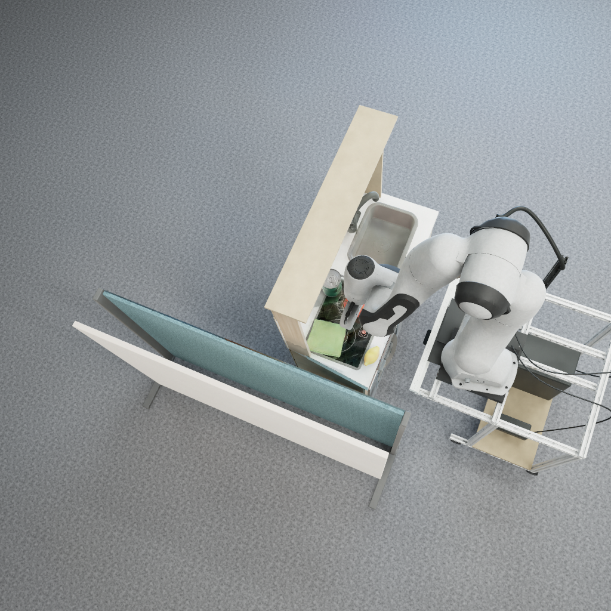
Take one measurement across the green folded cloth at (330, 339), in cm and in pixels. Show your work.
Real span ≈ 10.9 cm
Opposite edges: (309, 334), (343, 342)
Apparent span = √((343 - 309)² + (342 - 334)²) = 35 px
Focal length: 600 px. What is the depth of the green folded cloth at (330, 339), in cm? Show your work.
Depth = focal length · real span / apparent span = 600 · 10.9 / 35 = 186.9 cm
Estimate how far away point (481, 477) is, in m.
2.32
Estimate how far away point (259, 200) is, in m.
2.83
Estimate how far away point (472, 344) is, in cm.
144.1
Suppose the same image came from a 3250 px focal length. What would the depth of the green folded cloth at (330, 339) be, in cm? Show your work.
Depth = focal length · real span / apparent span = 3250 · 10.9 / 35 = 1012.1 cm
